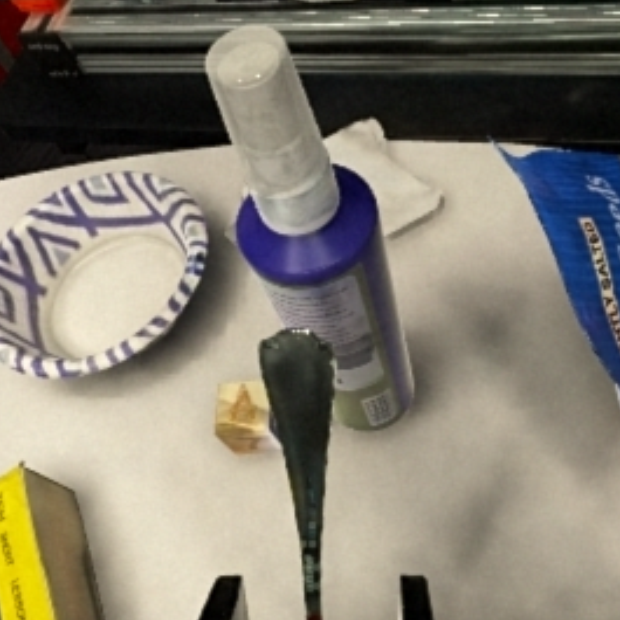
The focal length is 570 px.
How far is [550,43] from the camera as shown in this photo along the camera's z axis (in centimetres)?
40.4

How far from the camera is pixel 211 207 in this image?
43.5cm

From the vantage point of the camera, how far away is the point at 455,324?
331 millimetres

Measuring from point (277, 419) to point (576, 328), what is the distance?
0.730 feet

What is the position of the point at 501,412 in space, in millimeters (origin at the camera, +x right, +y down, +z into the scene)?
(103, 58, 291)

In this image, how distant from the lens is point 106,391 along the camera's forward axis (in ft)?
1.205

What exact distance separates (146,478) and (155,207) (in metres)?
0.178

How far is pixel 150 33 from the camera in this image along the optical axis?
0.495m

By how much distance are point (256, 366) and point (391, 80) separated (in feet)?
0.771

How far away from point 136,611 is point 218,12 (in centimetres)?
40.8

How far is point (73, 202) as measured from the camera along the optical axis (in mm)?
420

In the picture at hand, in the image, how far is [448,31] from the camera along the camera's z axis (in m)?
0.418

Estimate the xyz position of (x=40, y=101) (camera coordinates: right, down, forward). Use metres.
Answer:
(-0.210, -0.149, 0.543)

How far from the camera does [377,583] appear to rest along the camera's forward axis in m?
0.256
